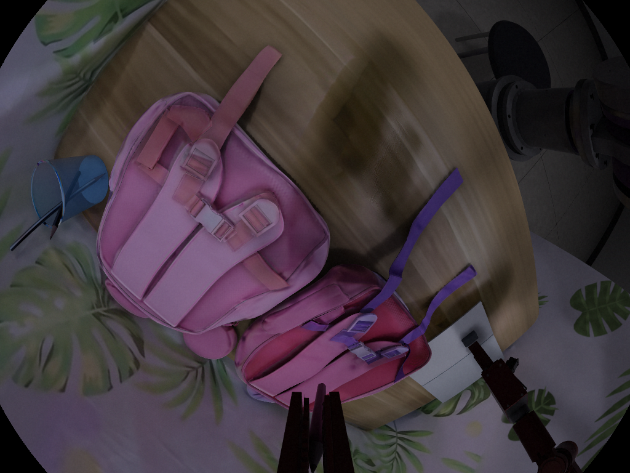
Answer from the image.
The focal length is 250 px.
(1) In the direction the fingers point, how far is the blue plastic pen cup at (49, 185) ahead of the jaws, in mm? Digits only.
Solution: 141
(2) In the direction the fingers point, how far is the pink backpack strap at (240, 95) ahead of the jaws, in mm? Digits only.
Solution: 192
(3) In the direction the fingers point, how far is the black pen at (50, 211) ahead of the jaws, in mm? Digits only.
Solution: 124
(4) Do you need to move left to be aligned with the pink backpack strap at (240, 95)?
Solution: Yes.
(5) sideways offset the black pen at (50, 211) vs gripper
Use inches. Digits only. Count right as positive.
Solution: -13.9
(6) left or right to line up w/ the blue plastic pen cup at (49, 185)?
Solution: left
